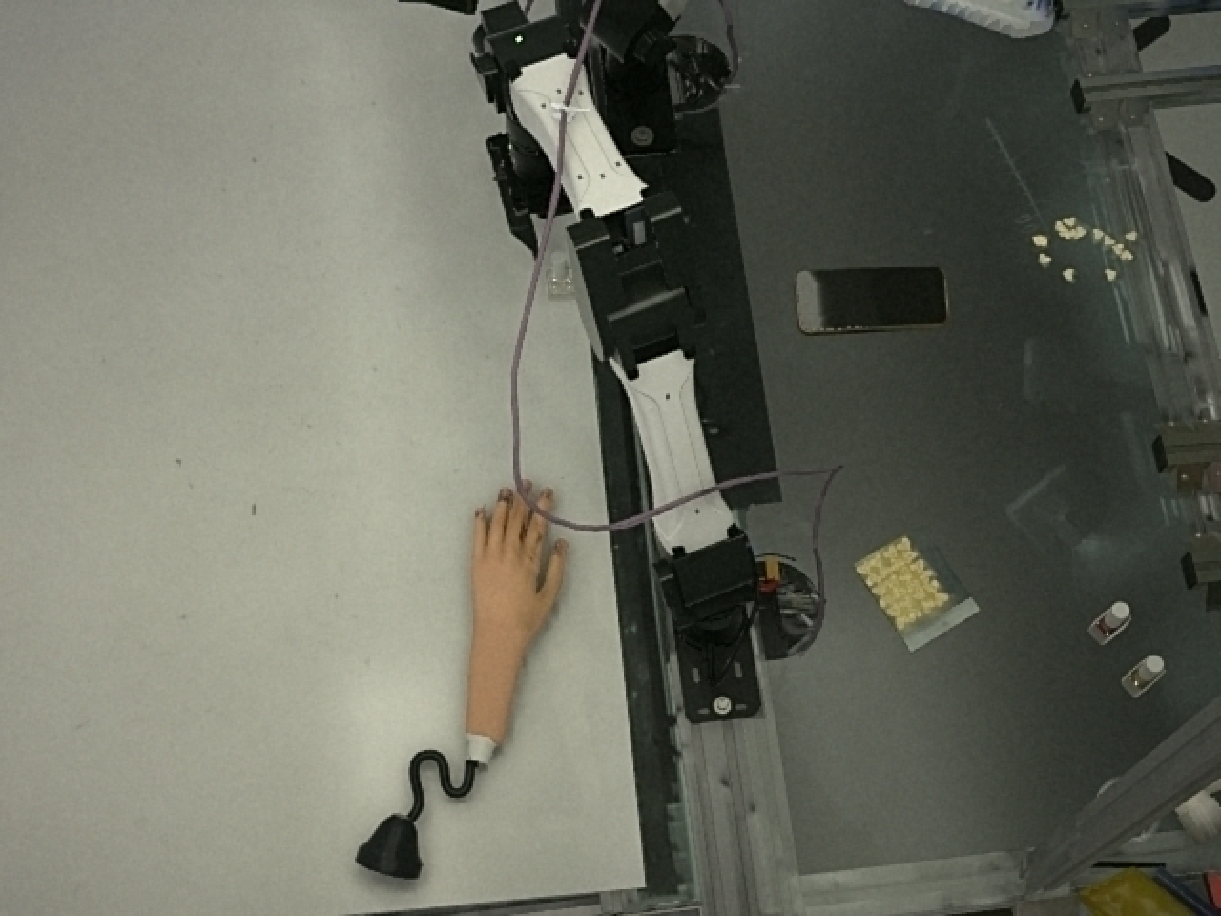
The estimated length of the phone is fifteen centimetres.
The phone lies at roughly one hundred seventy-nine centimetres from the camera.
